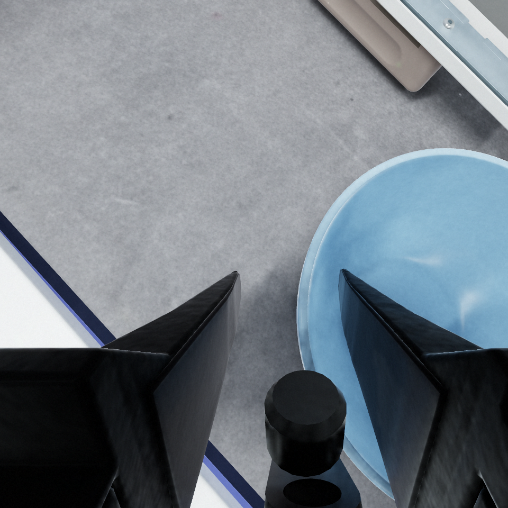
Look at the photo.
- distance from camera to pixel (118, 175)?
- 156 millimetres
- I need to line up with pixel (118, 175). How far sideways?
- Left by 83 millimetres
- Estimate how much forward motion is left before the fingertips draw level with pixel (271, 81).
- 97 millimetres
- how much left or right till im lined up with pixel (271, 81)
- Left by 13 millimetres
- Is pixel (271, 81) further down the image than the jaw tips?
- No
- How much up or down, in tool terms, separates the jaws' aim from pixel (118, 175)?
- Up by 30 millimetres
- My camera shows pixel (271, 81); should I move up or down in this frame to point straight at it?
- Up
